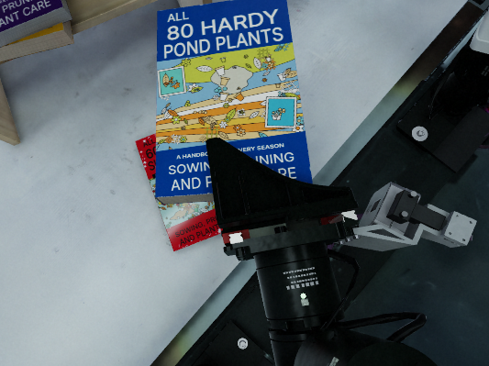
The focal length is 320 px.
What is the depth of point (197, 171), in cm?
27.0
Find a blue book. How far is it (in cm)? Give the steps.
Position in the image: (245, 55)
Edge pixels: (156, 109), (298, 89)
Span in pixels = √((298 - 156)² + (109 - 89)²) = 143 px
Actual span ≈ 12.9 cm
Distance = focal length · actual span / span in pixels = 320 · 12.9 / 143 = 28.9 cm
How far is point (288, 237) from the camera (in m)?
0.22
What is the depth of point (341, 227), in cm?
21.7
